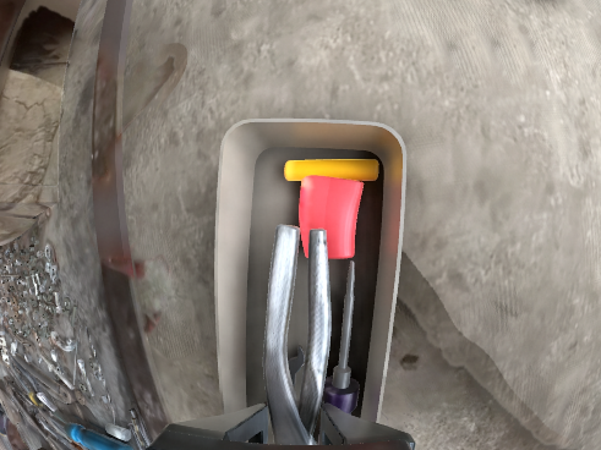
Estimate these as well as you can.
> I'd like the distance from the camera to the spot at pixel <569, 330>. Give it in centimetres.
12.1 centimetres
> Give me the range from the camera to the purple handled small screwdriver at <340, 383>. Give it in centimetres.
14.0 centimetres
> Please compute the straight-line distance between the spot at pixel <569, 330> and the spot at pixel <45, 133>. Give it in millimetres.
453 millimetres
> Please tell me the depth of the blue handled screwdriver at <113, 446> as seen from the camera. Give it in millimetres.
213 millimetres
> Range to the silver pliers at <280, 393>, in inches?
4.9 inches
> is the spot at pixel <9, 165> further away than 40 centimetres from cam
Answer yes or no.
No
